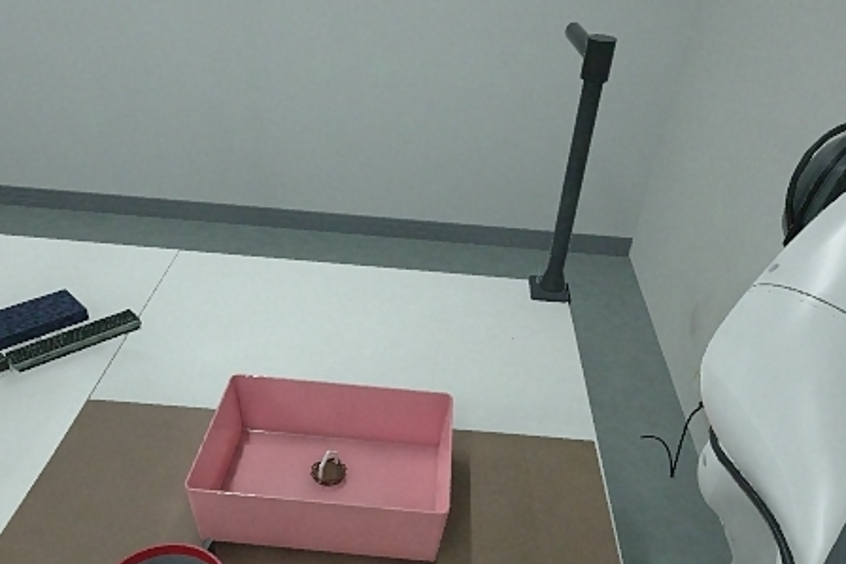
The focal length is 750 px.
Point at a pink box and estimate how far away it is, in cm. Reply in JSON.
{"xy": [238, 453], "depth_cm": 108.2}
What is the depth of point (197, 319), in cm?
136.1
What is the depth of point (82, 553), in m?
0.933
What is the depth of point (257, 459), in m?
1.075
